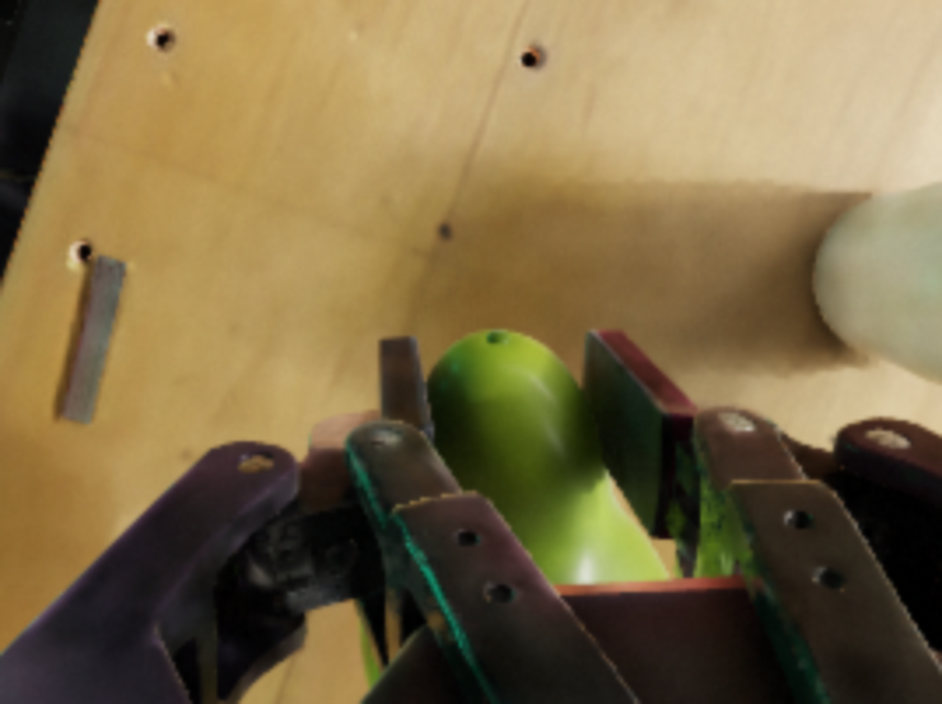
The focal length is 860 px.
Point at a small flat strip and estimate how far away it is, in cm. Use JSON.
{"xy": [106, 302], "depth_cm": 30.5}
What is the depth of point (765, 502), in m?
0.10
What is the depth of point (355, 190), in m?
0.31
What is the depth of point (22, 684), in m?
0.08
